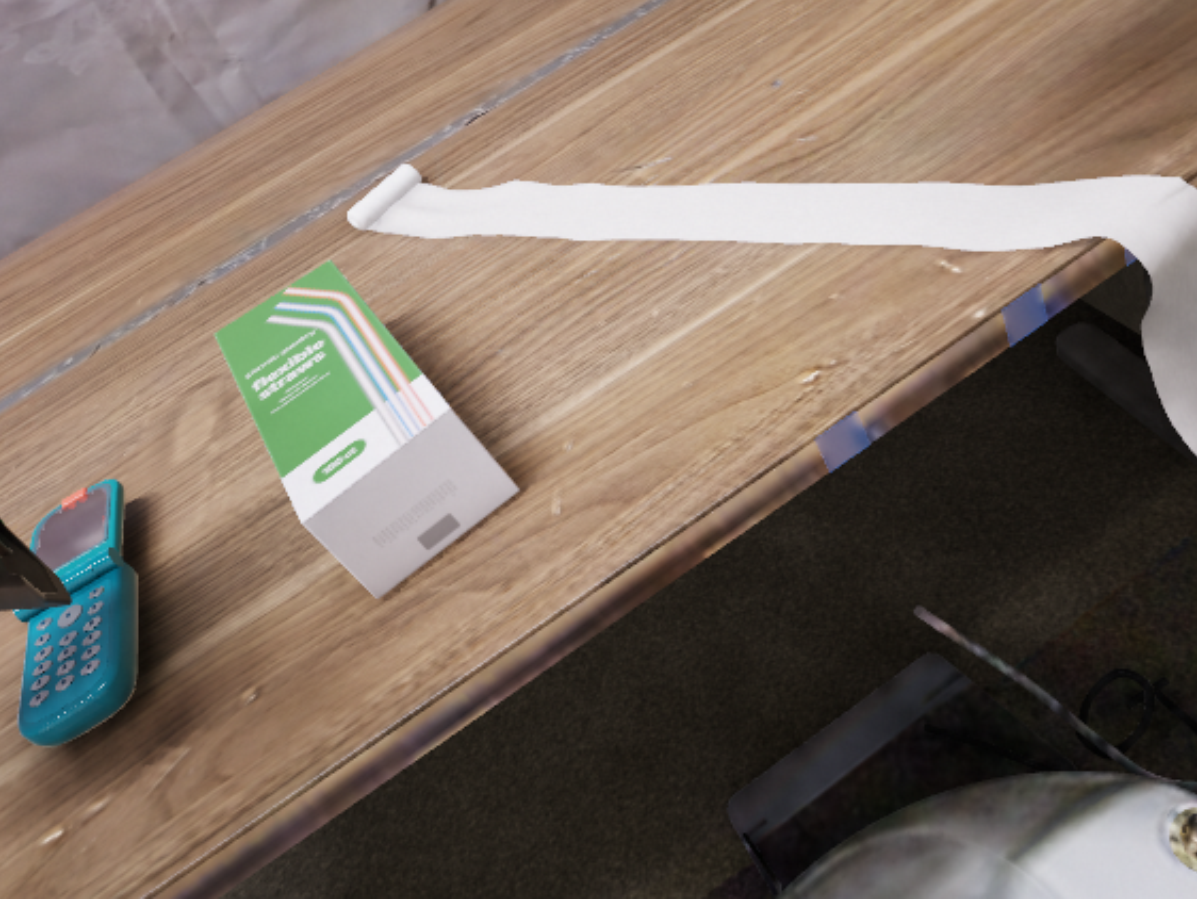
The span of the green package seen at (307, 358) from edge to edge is 7.3 centimetres.
